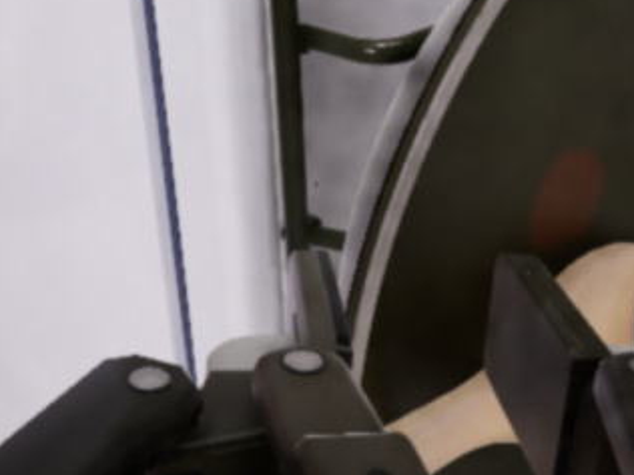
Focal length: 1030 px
What distance separates the spot at pixel column 151, row 377 from the camera? Give it in centimetres.
Answer: 11.8
Guess how far the spot at pixel column 151, row 279 is from the lens. Give it in centimetres.
Answer: 32.5
Who's closer to the camera, the spot at pixel column 586, row 203 or the stove grate seen at column 376, row 53?
Answer: stove grate seen at column 376, row 53
i need the depth for the spot at pixel column 9, row 213
Give it in centimetres.
Answer: 41.4
Given the spot at pixel column 372, row 371 and the spot at pixel column 578, row 409, return the one farther from the camera.
Answer: spot at pixel column 372, row 371
How far does the camera sit from the spot at pixel column 7, row 11? Give it in centimetres.
Answer: 34.1
